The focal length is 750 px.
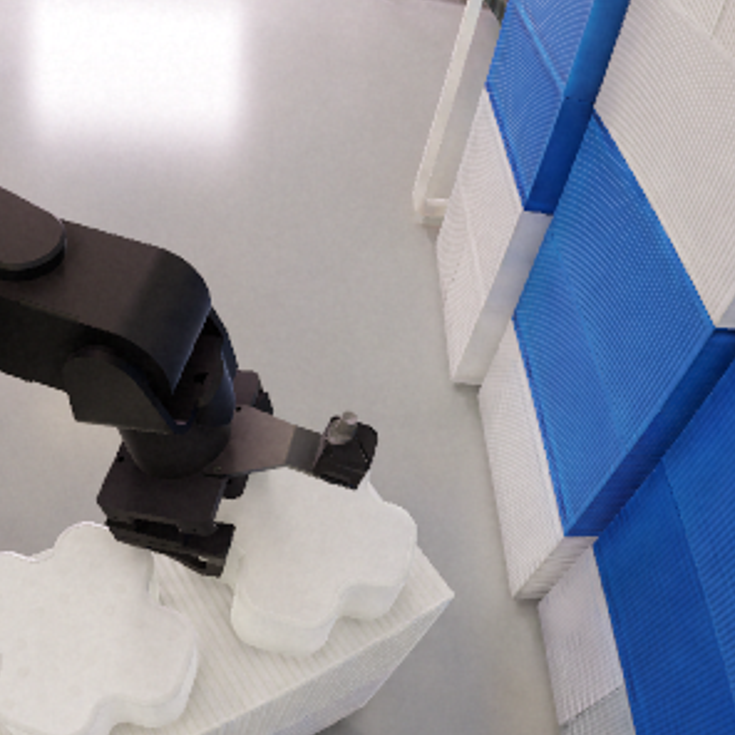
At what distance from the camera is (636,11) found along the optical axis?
0.588 metres

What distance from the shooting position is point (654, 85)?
0.568 m

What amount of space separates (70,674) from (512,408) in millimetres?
638

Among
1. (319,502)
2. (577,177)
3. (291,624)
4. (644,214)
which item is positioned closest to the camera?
(291,624)

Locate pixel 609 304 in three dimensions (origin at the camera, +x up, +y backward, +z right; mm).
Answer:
(53, -653, 220)

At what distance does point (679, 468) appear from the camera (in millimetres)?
577

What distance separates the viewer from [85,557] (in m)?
0.390

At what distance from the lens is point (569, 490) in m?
0.713

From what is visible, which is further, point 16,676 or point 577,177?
point 577,177

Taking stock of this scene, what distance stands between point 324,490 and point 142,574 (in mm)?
121

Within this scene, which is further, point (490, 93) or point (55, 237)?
point (490, 93)

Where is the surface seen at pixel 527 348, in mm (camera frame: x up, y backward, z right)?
(19, -851, 185)

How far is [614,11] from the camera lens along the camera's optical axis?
62.3 centimetres

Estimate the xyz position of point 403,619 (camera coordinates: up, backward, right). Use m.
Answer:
(-0.162, -0.462, 0.024)

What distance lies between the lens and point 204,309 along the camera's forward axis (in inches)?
13.59

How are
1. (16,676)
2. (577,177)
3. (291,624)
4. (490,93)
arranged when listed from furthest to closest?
1. (490,93)
2. (577,177)
3. (291,624)
4. (16,676)

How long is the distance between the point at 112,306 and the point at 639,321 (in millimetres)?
448

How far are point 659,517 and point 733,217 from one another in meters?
0.265

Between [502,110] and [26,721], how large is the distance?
2.774 feet

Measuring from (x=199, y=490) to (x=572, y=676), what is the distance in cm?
53.2

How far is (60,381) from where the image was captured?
1.075ft

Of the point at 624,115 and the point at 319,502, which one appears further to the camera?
the point at 624,115

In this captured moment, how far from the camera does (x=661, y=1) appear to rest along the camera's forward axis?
0.544 m
